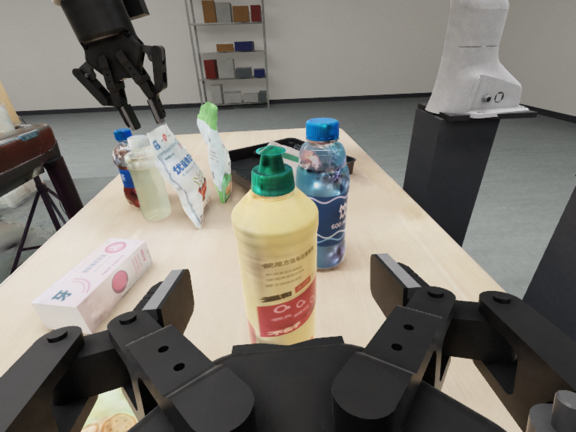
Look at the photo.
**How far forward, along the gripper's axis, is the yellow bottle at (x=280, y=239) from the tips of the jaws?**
Estimated 4.0 centimetres.

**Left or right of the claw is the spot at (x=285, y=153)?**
Right!

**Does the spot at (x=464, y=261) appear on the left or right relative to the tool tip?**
I'd say right.

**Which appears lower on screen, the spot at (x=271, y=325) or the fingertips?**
In the picture, the spot at (x=271, y=325) appears lower than the fingertips.

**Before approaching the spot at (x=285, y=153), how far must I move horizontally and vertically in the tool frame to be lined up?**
To line the gripper up with the spot at (x=285, y=153) in its own frame, it should move 1.7 centimetres to the right and 4.5 centimetres up.

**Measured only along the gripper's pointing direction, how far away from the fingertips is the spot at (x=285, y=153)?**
32.0 centimetres.

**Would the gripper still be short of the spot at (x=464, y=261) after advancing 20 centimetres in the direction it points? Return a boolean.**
true

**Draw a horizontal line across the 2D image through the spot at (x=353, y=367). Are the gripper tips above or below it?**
The gripper tips appear above the spot at (x=353, y=367) in the 2D image.

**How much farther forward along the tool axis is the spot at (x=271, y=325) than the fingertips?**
Something like 6.2 centimetres.

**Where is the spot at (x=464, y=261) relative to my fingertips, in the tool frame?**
It's 28.1 centimetres to the right, 11.1 centimetres down and 26.8 centimetres forward in the gripper's frame.

